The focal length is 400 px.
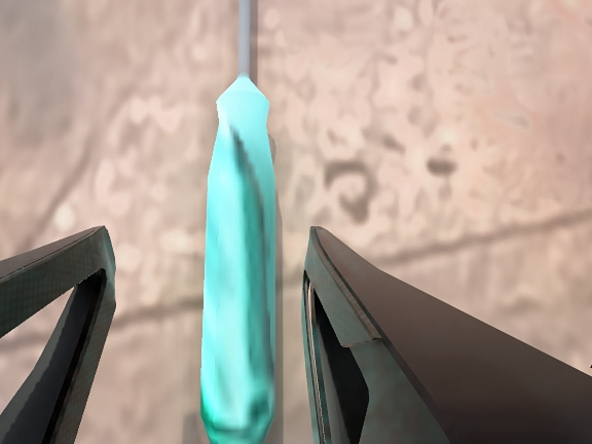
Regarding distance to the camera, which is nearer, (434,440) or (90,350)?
(434,440)

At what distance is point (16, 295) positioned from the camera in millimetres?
64

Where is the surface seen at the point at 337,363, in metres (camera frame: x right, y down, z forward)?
(0.009, 0.031, 0.089)

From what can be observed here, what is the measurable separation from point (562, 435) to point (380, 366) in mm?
19

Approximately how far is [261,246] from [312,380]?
0.069m

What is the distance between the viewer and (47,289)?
0.240ft

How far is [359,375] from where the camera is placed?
8.8cm

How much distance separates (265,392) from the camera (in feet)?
0.462

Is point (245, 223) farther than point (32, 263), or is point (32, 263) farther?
point (245, 223)

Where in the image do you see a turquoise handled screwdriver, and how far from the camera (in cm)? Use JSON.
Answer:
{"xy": [232, 371], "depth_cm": 13.7}

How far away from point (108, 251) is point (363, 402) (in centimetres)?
7.3

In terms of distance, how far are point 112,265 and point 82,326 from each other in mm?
20

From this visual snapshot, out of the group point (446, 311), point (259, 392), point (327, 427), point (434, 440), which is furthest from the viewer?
point (259, 392)

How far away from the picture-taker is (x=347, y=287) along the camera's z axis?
0.065 meters

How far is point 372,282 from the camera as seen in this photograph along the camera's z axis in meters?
0.067

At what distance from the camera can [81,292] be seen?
0.095 metres

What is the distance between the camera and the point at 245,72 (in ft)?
0.567

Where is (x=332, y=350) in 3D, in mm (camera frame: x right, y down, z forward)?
(8, 29, 91)
